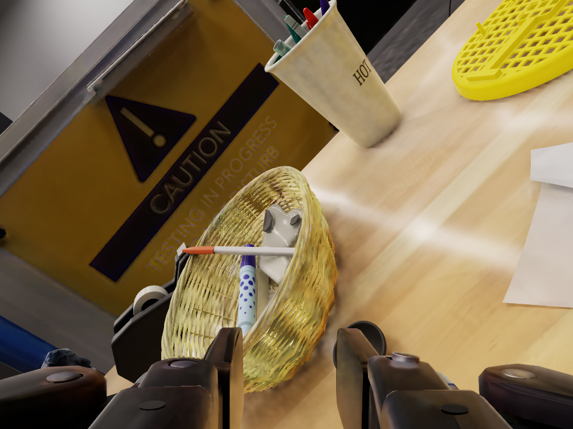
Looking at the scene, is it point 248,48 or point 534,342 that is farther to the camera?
point 248,48

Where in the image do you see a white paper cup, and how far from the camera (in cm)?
[355,95], 39.7 cm

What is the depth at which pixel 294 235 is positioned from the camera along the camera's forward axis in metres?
0.372

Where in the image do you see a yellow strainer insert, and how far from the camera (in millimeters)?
[490, 85], 322 millimeters

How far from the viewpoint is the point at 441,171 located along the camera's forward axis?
318 millimetres

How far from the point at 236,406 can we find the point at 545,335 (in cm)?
15.6

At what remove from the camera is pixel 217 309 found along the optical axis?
0.393 m

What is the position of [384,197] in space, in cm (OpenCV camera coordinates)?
(8.5, -1.5, 35.3)

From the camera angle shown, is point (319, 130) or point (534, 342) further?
point (319, 130)

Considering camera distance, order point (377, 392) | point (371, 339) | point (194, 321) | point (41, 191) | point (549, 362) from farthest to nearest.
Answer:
point (41, 191), point (194, 321), point (371, 339), point (549, 362), point (377, 392)

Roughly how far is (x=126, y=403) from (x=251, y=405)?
0.282 m

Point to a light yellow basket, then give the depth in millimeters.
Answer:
(308,292), 267 millimeters

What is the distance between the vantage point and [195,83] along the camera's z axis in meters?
1.151

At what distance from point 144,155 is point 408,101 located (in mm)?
858

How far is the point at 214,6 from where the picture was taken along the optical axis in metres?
1.144

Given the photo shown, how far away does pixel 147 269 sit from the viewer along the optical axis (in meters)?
1.167

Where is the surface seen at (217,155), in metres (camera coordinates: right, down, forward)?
(-0.203, -0.173, 1.201)

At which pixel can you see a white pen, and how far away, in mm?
(237,251), 383 mm

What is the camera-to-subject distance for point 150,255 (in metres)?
1.165

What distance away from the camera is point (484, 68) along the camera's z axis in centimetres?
33.3

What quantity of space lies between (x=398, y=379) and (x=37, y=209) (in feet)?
3.856
